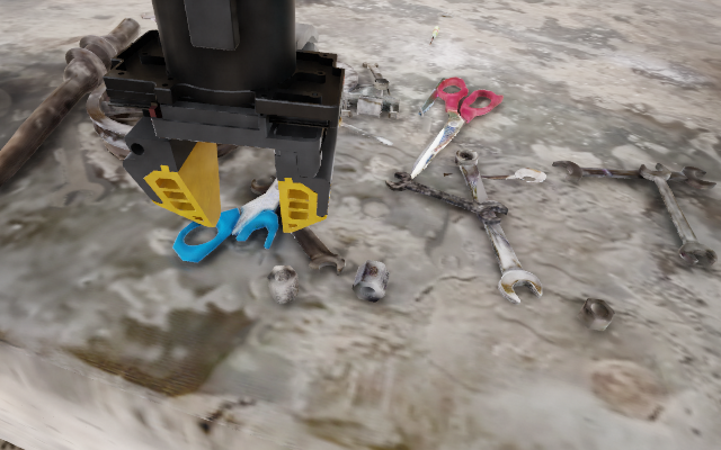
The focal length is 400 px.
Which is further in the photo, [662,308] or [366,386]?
[662,308]

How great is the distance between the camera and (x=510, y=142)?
1.433 ft

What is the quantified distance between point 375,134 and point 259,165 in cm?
12.8

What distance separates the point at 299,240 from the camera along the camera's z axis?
311 mm

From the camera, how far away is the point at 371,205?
1.145 ft

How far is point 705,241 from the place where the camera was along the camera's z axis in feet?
1.133

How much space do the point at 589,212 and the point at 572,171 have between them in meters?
0.052

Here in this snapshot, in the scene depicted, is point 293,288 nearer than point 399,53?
Yes

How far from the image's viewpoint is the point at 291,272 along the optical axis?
0.879ft

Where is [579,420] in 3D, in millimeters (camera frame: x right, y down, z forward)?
(121, 108, 223)

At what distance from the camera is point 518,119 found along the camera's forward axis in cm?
47.5

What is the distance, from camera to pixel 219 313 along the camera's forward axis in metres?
0.268

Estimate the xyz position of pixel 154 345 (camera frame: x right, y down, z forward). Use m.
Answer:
(-0.126, 0.074, 0.248)

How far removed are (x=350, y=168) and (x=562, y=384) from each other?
0.247m

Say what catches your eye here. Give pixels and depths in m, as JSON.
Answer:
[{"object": "rusty metal rod", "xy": [97, 63], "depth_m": 0.455}, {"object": "long grey combination wrench", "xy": [508, 261], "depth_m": 0.302}, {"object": "small grey nut", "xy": [283, 294], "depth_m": 0.266}, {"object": "red-handled scissors", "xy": [451, 106], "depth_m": 0.465}, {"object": "dark open end wrench", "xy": [480, 209], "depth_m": 0.337}]

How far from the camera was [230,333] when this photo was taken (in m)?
0.258

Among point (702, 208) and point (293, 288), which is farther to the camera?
point (702, 208)

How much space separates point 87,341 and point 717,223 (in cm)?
50.5
